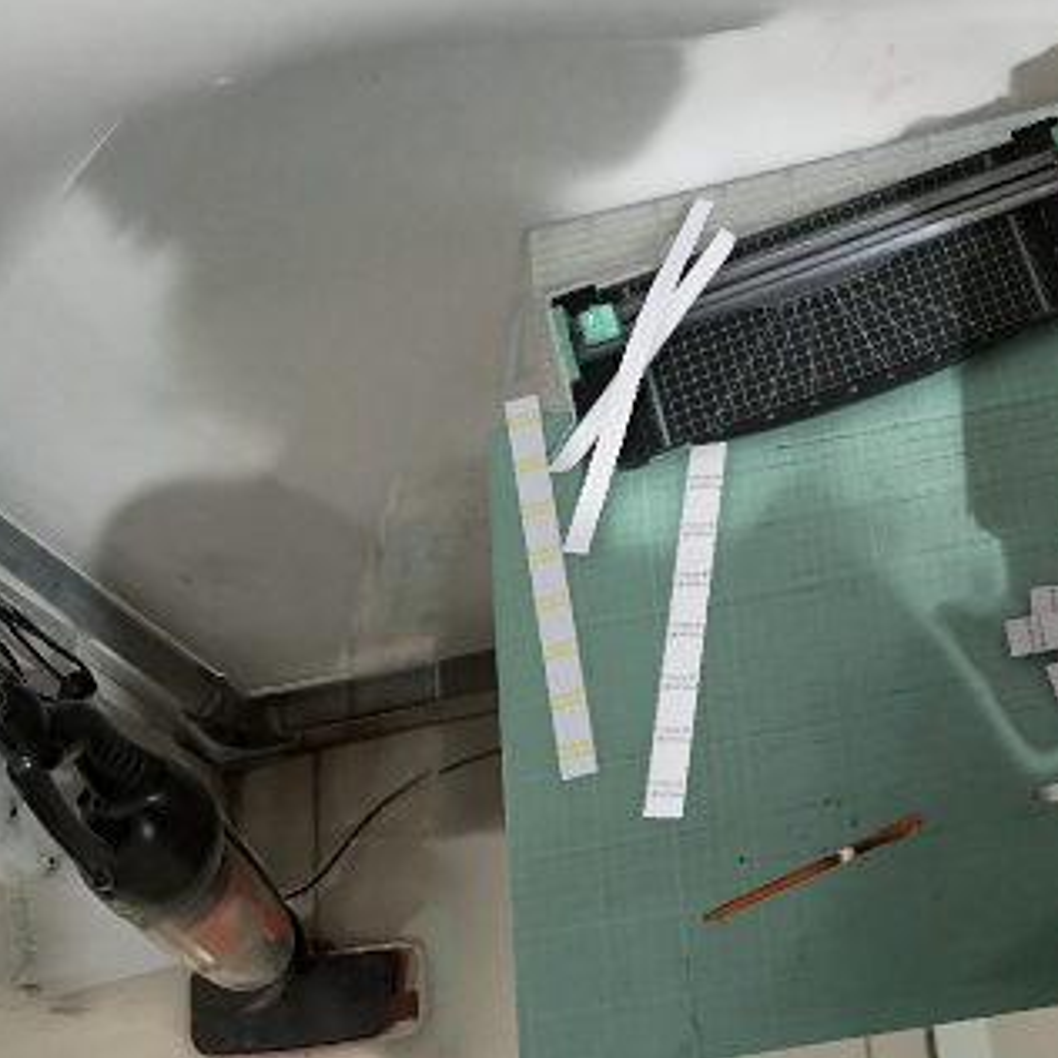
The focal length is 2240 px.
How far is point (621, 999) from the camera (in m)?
1.353
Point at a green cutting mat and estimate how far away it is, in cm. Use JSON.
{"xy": [905, 708], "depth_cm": 139.6}
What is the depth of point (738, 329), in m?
1.540
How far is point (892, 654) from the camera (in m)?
1.414
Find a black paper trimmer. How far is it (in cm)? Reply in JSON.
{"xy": [778, 306], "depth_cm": 154.1}
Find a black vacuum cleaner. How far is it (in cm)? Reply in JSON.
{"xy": [256, 992], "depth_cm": 223.2}
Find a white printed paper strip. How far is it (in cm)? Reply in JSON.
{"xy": [664, 751], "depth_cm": 141.5}
